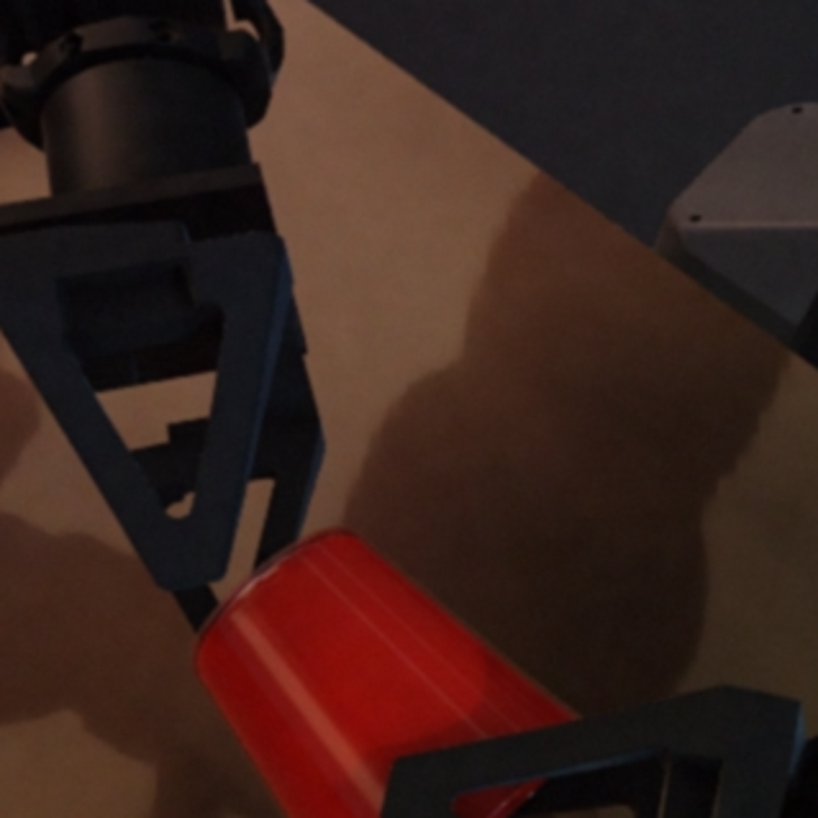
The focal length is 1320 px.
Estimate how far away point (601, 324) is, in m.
0.638
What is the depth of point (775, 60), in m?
1.820
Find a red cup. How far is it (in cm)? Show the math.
Location: (324, 698)
Edge pixels: (276, 804), (446, 606)
Size in the image = sqrt((446 - 276)^2 + (804 - 606)^2) = 261 px
Real size: about 6.1 cm
Distance = focal length * real size / size in the image = 1320 * 6.1 / 261 = 30.9 cm
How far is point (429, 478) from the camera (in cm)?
58.4
